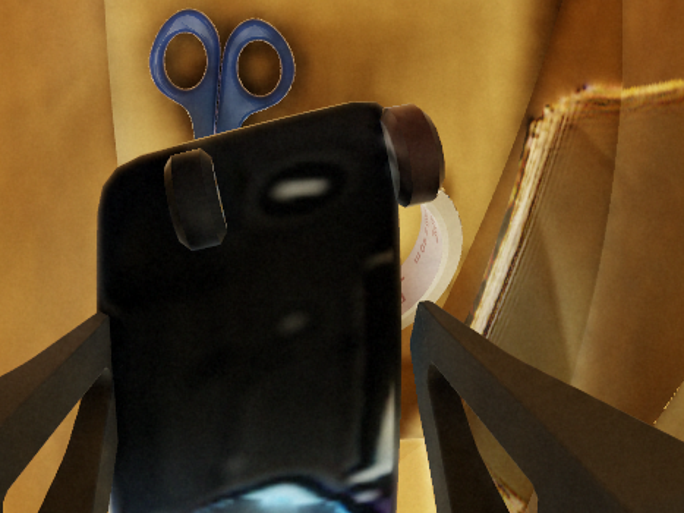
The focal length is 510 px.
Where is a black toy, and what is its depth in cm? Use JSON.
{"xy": [276, 244], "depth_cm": 10.3}
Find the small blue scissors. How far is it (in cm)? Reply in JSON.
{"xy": [235, 115], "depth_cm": 18.6}
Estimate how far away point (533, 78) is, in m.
0.18
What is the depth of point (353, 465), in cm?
10.5
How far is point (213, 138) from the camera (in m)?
0.10
